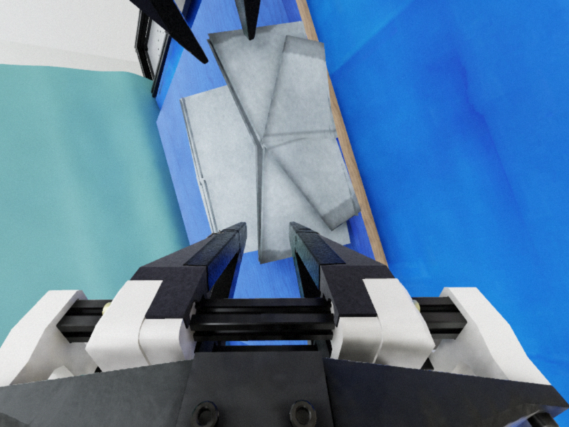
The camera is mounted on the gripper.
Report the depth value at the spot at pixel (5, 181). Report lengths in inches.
18.9 inches
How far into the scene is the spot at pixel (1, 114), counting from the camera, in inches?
19.6 inches
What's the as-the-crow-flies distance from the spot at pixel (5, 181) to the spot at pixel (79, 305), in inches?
25.9 inches
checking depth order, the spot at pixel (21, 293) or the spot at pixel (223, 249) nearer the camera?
the spot at pixel (223, 249)
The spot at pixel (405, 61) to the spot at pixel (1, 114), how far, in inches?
30.5 inches
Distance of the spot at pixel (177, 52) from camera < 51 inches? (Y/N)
Y
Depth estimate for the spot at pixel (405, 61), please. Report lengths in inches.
8.5 inches
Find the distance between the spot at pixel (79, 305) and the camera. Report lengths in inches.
3.1 inches
